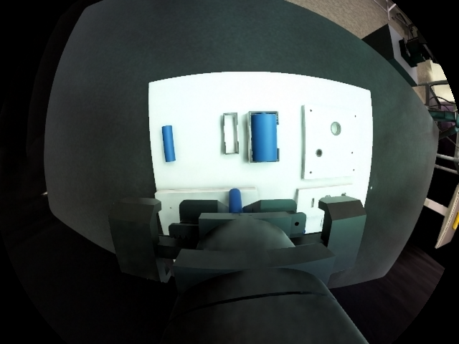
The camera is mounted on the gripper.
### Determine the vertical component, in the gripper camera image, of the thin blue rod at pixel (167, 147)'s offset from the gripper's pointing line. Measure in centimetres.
7.6 cm up.

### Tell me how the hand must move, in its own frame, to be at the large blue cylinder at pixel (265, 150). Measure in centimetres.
3.5 cm right, then 7.1 cm up, then 0.9 cm forward.

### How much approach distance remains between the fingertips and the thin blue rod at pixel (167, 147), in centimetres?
2.6 cm.

